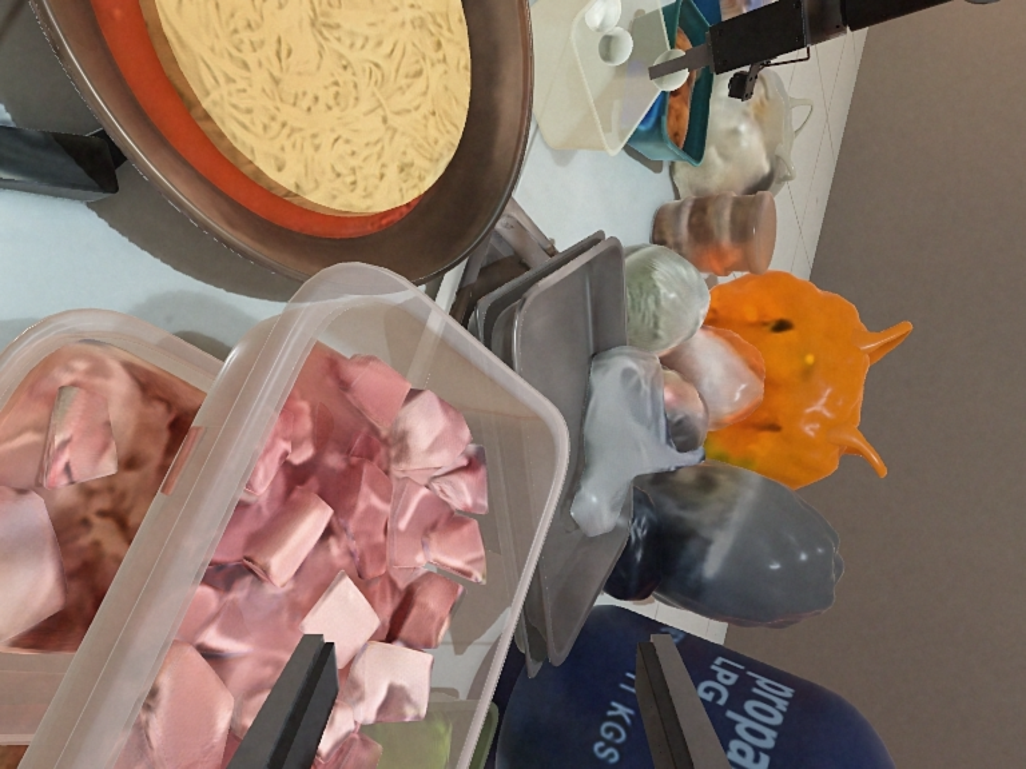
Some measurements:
the pork chunk at <361, 385> aperture needed = 4.4 cm
depth of the pork chunk at <361, 385> = 35.3 cm
